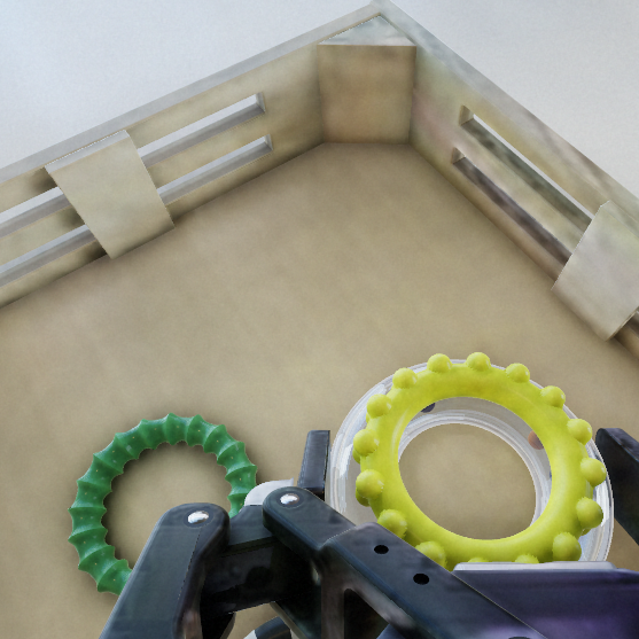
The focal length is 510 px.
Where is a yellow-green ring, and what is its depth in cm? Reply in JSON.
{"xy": [384, 421], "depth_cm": 14.0}
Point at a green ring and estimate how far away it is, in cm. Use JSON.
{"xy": [93, 480], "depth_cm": 17.2}
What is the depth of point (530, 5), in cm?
30.5
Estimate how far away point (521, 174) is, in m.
0.20
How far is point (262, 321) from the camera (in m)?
0.21
